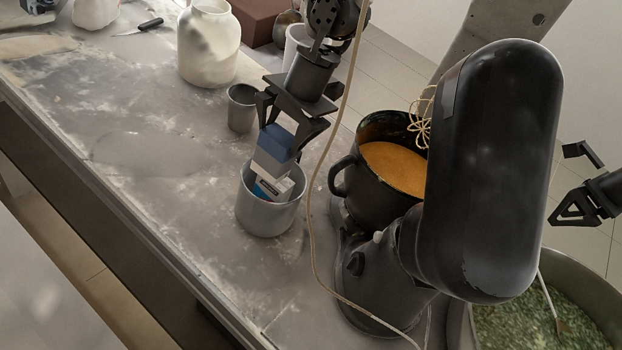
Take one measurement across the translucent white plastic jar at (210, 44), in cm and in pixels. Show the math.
Real span ≈ 14.9 cm
Edge pixels: (177, 44), (239, 44)
Span in the image = 239 - 177 = 62 px
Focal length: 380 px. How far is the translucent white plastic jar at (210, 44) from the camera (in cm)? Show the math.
Distance = focal length * real span / span in the image = 380 * 14.9 / 62 = 91.3 cm
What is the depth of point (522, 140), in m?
0.402
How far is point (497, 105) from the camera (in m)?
0.408
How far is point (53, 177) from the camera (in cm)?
117.8
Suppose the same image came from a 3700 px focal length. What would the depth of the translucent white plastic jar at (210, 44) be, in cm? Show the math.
Distance = focal length * real span / span in the image = 3700 * 14.9 / 62 = 889.2 cm
